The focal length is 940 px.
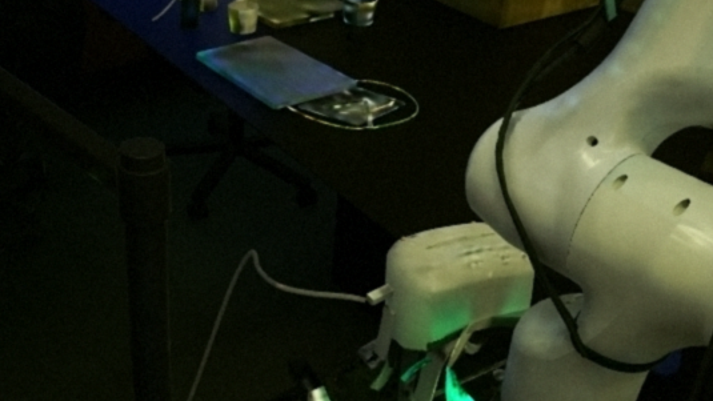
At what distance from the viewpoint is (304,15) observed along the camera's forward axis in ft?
7.545

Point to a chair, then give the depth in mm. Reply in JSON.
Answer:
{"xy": [237, 145], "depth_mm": 3007}

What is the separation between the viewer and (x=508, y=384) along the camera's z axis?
799 mm

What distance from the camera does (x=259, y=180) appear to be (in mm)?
3069

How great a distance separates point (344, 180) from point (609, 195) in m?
1.031

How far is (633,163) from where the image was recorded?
0.687m

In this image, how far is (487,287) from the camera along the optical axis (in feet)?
3.079

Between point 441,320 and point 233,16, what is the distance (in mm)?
1425

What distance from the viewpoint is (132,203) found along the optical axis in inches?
24.22

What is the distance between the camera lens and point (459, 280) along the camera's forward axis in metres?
0.914

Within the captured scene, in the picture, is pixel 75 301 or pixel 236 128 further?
pixel 236 128

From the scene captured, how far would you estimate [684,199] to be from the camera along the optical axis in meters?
0.653

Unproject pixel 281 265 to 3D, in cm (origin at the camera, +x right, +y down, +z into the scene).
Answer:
(-21.2, 18.6, 268.3)

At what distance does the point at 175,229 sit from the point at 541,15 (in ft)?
3.980

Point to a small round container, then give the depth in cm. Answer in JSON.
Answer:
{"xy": [364, 8], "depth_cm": 228.3}

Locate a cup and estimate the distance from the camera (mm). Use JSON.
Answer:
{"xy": [247, 13], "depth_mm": 2185}

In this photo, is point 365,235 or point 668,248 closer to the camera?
point 668,248

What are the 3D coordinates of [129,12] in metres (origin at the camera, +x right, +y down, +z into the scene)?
(-0.546, -0.453, 2.277)

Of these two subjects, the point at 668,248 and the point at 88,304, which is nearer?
the point at 668,248

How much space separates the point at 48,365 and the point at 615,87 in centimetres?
190.1
